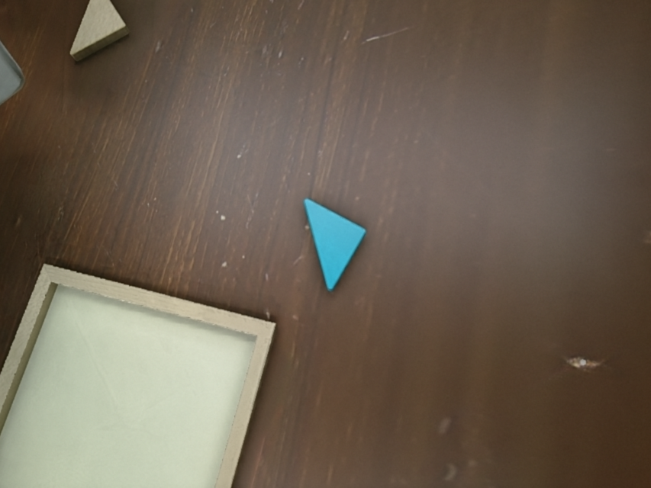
Seen from the camera, of pixel x=301, y=431 and pixel x=495, y=69 the further one is pixel x=495, y=69.
The range from the camera to pixel x=20, y=83 is 24 cm.
From the lens, pixel x=231, y=317 is about 32 cm away.
Pixel x=142, y=125 has a depth from the camera of 37 cm.
